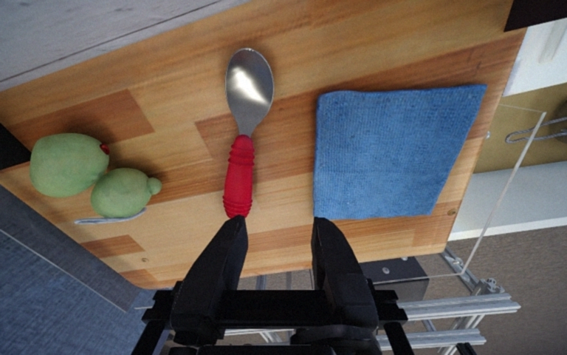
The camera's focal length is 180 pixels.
Which is further off, the green plush toy located at (73, 157) or the point at (464, 282)? Tell me briefly. -> the point at (464, 282)
Which is further off, the point at (425, 198) or the blue folded cloth located at (378, 153)? Tell me briefly. -> the point at (425, 198)
Which is further off, the point at (514, 306) or the red handled spoon located at (244, 103)? Tell me briefly. -> the point at (514, 306)
is the point at (368, 5) behind the point at (440, 148) depth-wise -> No.
What depth does the camera see the point at (332, 87) at (centimetres)? Tell me briefly. -> It's about 11.1cm away.
What distance is there between the green plush toy located at (73, 157) and the blue folded cloth located at (378, 153) (centimetres)? Tell me briefly. -> Roughly 20.1cm in a straight line.
